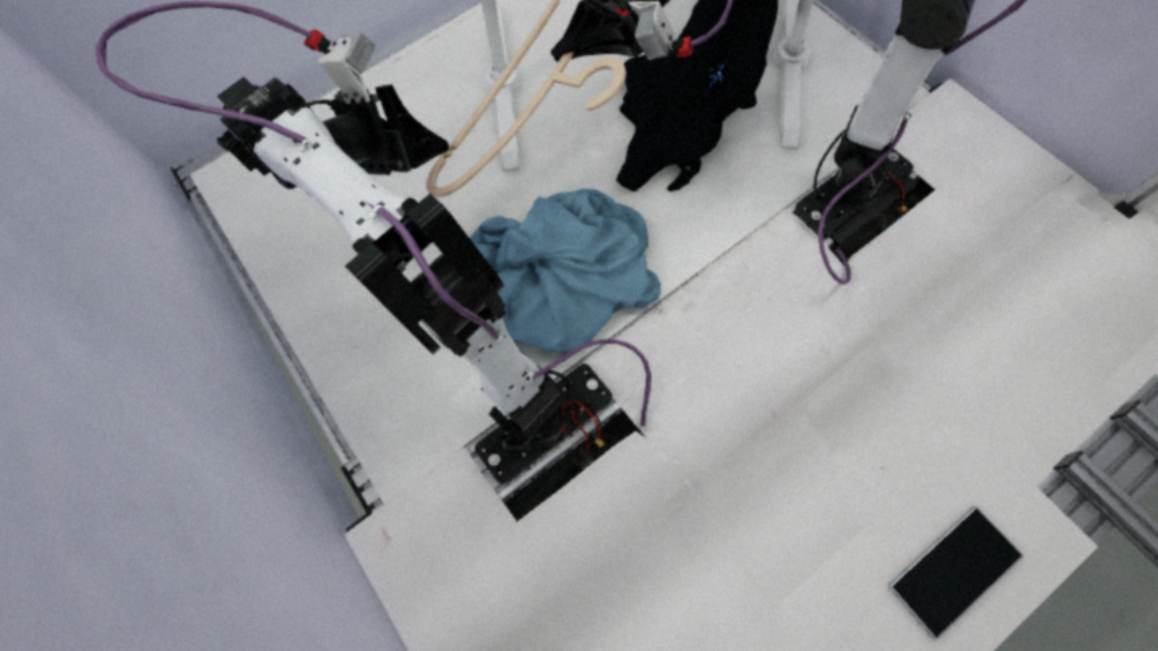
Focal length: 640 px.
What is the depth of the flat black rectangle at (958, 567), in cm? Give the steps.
Real size ≈ 15.8 cm
Edges: (911, 613), (998, 530)
Apparent size = sqrt((998 - 911)^2 + (613 - 530)^2) = 120 px
Distance = focal length * real size / apparent size = 640 * 15.8 / 120 = 84.3 cm
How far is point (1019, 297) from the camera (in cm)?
94.6
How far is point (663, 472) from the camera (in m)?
0.881
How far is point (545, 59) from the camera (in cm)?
119.3
